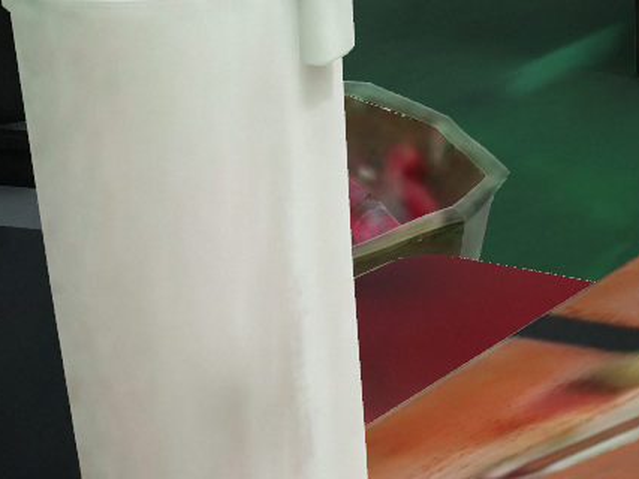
The distance between the lens and the point at (374, 394) is 1.37 m.
From the viewpoint, the point at (437, 244) is farther than the point at (289, 250) by approximately 1.50 m.
The distance of the point at (388, 274) from the point at (374, 394) is about 0.17 m.
From the lens, the point at (439, 204) is about 2.29 m away.
Behind the point at (262, 99), at a greater camera distance, sits the point at (388, 274), by 0.99 m.
The point at (437, 244) and the point at (439, 204) are 0.24 m apart.
Looking through the camera, the point at (359, 467) is about 0.58 m away.
